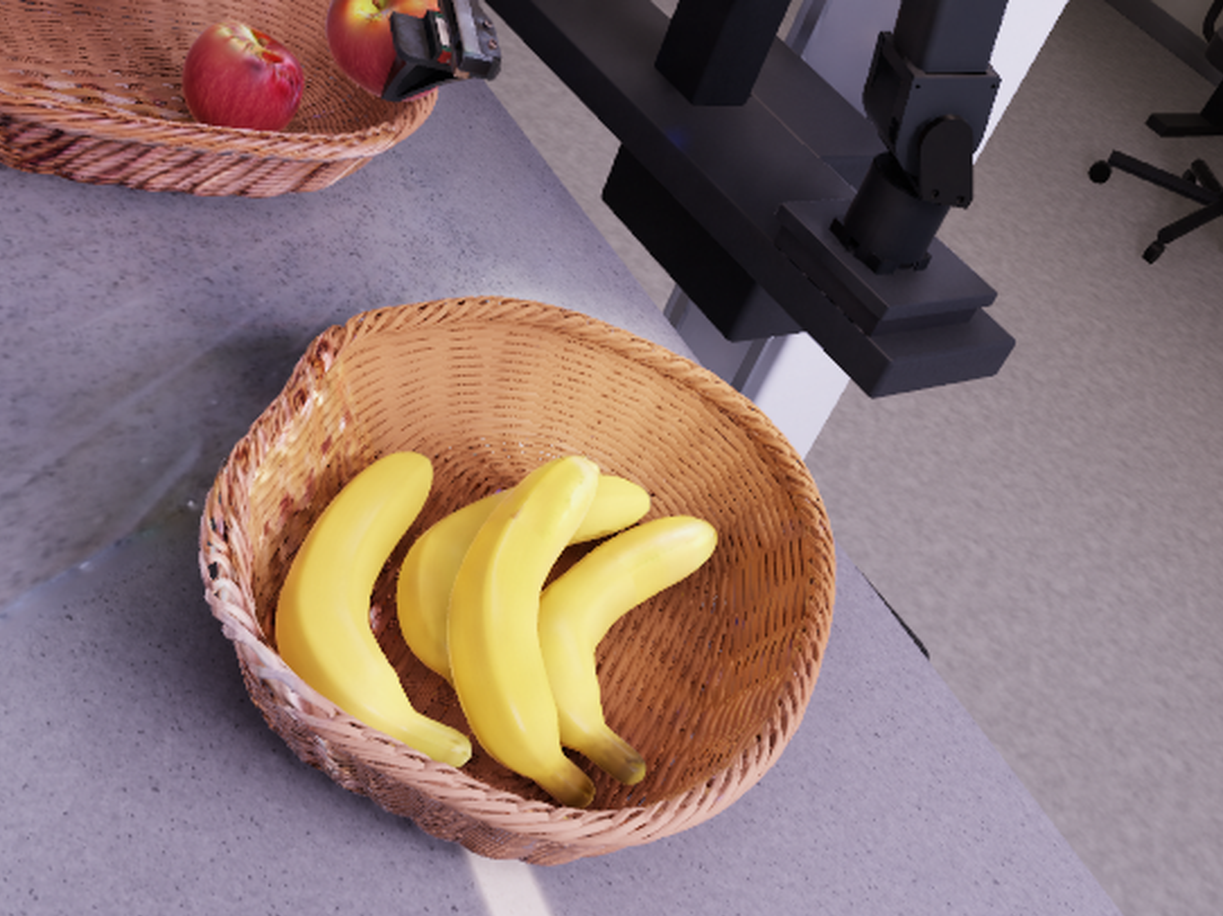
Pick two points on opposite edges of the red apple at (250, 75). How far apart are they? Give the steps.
Actual size ≈ 7.5 cm
Opposite edges: (182, 69), (304, 81)
Size in the image = √((304 − 182)² + (81 − 69)²) = 123 px
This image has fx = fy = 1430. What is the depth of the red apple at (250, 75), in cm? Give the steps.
Depth = focal length × actual size ÷ size in the image = 1430 × 7.5 ÷ 123 = 87.2 cm
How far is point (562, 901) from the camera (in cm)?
64.0
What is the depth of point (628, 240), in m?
2.672
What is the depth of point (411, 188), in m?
1.009
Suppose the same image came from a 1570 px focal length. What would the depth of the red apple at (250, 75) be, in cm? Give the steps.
Depth = focal length × actual size ÷ size in the image = 1570 × 7.5 ÷ 123 = 95.7 cm
